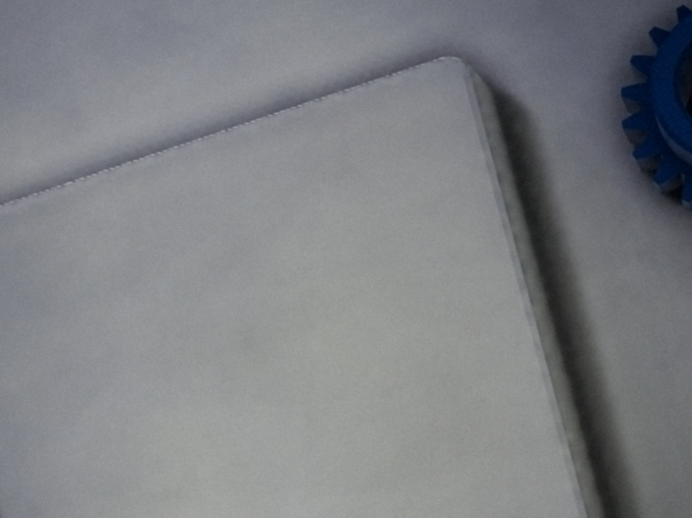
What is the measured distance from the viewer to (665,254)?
13.4cm

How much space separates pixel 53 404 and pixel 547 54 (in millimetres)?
72

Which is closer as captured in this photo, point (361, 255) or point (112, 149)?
point (361, 255)

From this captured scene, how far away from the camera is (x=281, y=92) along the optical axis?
14.8cm

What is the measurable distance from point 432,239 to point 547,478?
0.028 metres

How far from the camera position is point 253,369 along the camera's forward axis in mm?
133

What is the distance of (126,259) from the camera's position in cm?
13.9

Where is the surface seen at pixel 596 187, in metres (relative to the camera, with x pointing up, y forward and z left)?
(0.008, 0.136, -0.028)

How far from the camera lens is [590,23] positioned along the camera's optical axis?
137 mm

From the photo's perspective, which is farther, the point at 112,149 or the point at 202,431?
the point at 112,149

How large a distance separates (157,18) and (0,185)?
0.104 ft

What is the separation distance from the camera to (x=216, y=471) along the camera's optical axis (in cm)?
13.4

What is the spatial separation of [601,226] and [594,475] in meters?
0.028

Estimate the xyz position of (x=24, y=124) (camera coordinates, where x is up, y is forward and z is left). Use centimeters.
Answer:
(1.8, 15.9, 4.4)

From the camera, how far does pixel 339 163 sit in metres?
0.131

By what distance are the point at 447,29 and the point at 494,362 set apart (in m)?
0.042

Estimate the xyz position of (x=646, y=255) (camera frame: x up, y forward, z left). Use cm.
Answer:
(0.0, 13.4, -3.4)

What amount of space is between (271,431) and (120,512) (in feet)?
0.071

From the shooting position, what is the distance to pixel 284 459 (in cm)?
13.2

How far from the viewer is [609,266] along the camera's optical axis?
135mm
